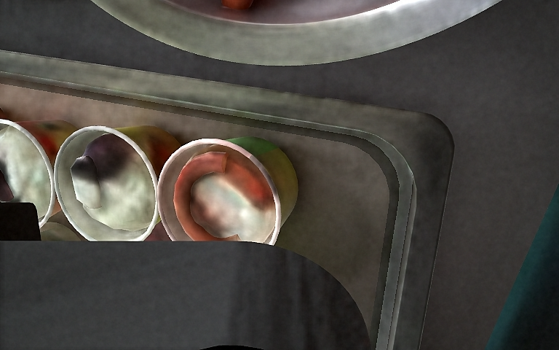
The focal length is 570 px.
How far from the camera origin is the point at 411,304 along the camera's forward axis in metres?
0.32

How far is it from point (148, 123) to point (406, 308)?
237mm

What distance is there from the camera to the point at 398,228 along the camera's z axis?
377mm

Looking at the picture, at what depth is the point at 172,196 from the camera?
1.272ft

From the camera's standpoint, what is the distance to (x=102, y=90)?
43.9 cm

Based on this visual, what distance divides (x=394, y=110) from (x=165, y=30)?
0.12 m

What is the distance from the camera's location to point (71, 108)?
0.46 m

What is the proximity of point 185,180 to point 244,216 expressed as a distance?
45 mm

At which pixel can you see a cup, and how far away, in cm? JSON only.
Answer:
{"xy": [234, 181], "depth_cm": 35.7}

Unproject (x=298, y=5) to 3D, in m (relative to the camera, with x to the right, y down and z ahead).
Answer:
(0.010, -0.092, 0.307)

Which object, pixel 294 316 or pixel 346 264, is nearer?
pixel 294 316

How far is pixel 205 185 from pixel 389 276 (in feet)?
0.46

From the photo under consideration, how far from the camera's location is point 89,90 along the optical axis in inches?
17.51

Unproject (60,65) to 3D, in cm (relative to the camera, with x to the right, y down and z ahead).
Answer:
(-14.2, -7.1, 36.6)

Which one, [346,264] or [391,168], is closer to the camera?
[391,168]

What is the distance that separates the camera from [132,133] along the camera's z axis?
394 mm

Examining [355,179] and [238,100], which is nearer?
[238,100]

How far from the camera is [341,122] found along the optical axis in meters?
0.30
